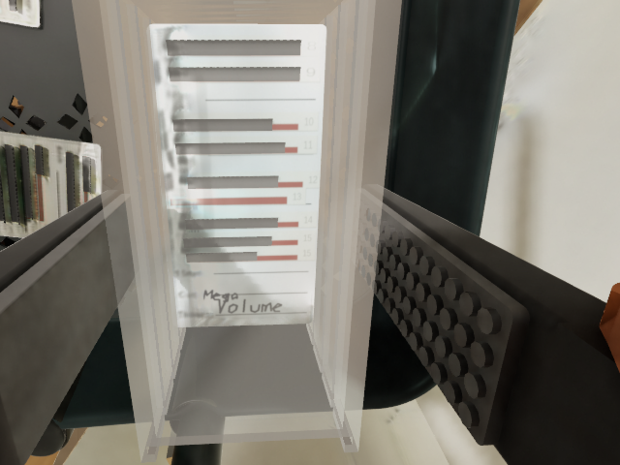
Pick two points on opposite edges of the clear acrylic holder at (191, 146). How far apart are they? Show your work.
Physical span ≈ 5.7 cm
Opposite edges: (106, 231), (379, 231)
Apparent span = 379 - 106 = 273 px
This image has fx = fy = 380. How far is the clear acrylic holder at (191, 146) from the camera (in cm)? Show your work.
Distance = focal length · physical span / apparent span = 380 · 5.7 / 273 = 7.9 cm
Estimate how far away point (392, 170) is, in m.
0.190
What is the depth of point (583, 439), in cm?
3.7
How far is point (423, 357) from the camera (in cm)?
6.3
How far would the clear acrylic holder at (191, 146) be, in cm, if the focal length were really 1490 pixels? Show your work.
Distance = focal length · physical span / apparent span = 1490 · 5.7 / 273 = 31.1 cm
